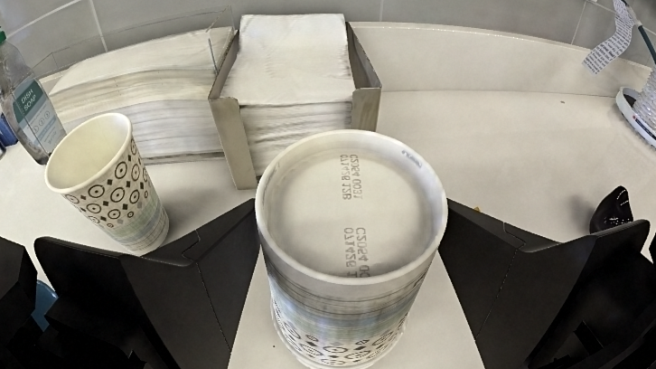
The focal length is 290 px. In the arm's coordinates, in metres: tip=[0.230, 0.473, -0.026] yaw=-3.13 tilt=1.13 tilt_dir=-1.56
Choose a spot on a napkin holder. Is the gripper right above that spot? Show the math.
Napkin holder: at (222, 111)
Spot straight below the gripper: (343, 247)
Error right in the image ≈ -0.090 m
Error up in the image ≈ 0.120 m
Image right, in the arm's axes = (cos(yaw), sin(yaw)) = (cos(-3.13), sin(-3.13)) = (-1.000, -0.012)
Image up, in the arm's axes = (-sin(yaw), cos(yaw)) = (0.012, -1.000)
Move = error right × image right + error up × image up = -0.090 × (-1.000, -0.012) + 0.120 × (0.012, -1.000) = (0.091, -0.119) m
Goal = tip + move = (0.230, 0.473) + (0.091, -0.119) = (0.321, 0.354) m
Distance to move = √(0.091² + (-0.119)²) = 0.150 m
Lined up (within 0.02 m)? 0.150 ≥ 0.02, so no
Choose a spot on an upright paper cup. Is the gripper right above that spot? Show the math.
Upright paper cup: at (98, 151)
Spot straight below the gripper: (343, 247)
Error right in the image ≈ -0.219 m
Error up in the image ≈ 0.094 m
Image right, in the arm's axes = (cos(yaw), sin(yaw)) = (cos(-3.13), sin(-3.13)) = (-1.000, -0.012)
Image up, in the arm's axes = (-sin(yaw), cos(yaw)) = (0.012, -1.000)
Move = error right × image right + error up × image up = -0.219 × (-1.000, -0.012) + 0.094 × (0.012, -1.000) = (0.220, -0.091) m
Goal = tip + move = (0.230, 0.473) + (0.220, -0.091) = (0.450, 0.382) m
Distance to move = √(0.220² + (-0.091)²) = 0.238 m
Lined up (within 0.02 m)? 0.238 ≥ 0.02, so no
